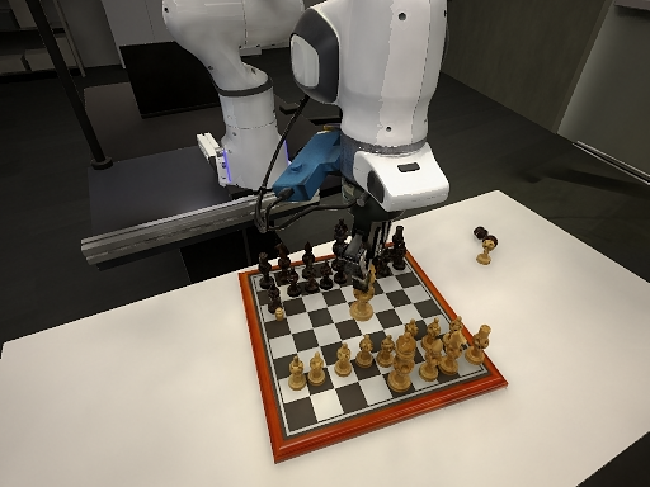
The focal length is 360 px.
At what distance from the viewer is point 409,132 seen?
13.29 inches

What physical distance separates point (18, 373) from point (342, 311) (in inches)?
21.26

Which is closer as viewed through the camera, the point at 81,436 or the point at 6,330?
the point at 81,436

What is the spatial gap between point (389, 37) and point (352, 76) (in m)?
0.046

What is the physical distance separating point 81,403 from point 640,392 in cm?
86.4

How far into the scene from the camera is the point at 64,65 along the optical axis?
84.6cm

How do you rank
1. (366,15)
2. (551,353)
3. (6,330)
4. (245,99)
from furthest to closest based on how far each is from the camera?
1. (6,330)
2. (245,99)
3. (551,353)
4. (366,15)

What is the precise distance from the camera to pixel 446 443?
513 mm

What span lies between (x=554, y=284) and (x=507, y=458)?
400 mm

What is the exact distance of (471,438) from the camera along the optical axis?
20.41 inches

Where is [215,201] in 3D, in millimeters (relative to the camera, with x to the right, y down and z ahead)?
(-266, -103, 883)

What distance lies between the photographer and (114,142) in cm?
114.2

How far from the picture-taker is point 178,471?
1.584 feet

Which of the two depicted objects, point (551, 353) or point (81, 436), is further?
point (551, 353)

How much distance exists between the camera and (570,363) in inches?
24.13

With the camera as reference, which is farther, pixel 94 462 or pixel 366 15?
pixel 94 462

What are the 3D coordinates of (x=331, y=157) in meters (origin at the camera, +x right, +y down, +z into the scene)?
(0.008, -0.094, 0.401)

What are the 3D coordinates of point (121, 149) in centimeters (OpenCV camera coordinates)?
(-61.9, -28.7, 110.8)

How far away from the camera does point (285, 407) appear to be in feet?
1.742

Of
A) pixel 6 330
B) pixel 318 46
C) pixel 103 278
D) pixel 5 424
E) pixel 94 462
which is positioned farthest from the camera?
pixel 103 278

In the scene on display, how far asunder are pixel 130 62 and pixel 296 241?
1.132 meters

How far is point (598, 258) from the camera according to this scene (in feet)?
2.692

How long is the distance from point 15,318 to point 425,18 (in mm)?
1998
